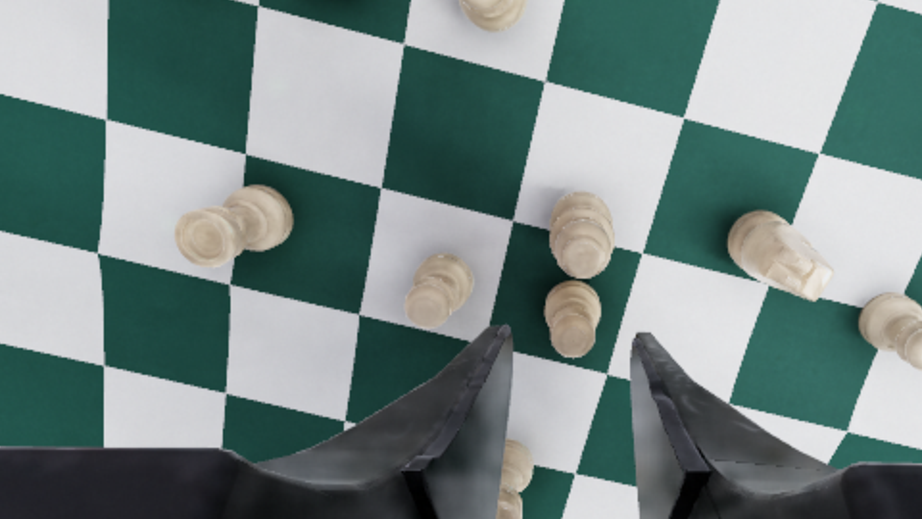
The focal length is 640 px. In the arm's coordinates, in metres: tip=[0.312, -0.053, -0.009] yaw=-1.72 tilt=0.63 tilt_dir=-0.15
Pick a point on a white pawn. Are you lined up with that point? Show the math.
White pawn: pixel (496, 0)
Going straight down, the gripper lands at: (566, 273)
Gap right in the image ≈ -0.014 m
Gap up in the image ≈ 0.067 m
Image right, in the arm's axes = (cos(yaw), sin(yaw)) = (cos(-1.72), sin(-1.72)) = (-0.149, -0.989)
Image up, in the arm's axes = (-sin(yaw), cos(yaw)) = (0.989, -0.149)
Move = gap right × image right + gap up × image up = -0.014 × (-0.149, -0.989) + 0.067 × (0.989, -0.149) = (0.068, 0.004) m
Target = tip + move = (0.312, -0.053) + (0.068, 0.004) = (0.380, -0.049) m
Distance to move = √(0.068² + 0.004²) = 0.068 m
Lined up (within 0.02 m)? 0.068 ≥ 0.02, so no
